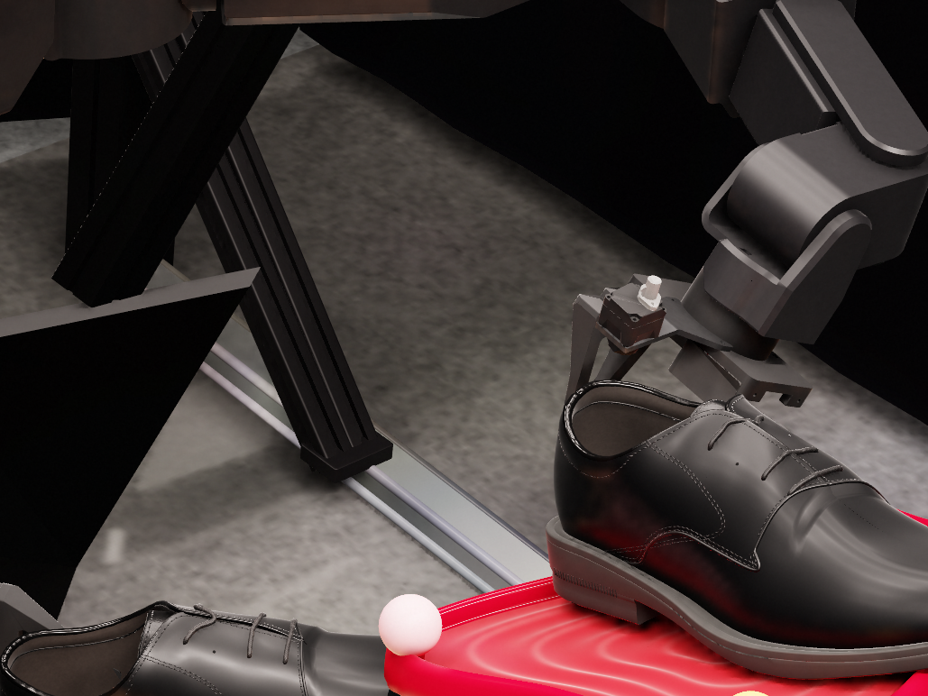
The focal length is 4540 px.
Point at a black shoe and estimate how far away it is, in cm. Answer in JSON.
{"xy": [663, 468], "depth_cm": 216.7}
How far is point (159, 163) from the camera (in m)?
3.53
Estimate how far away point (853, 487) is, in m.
2.14
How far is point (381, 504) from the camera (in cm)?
403.3
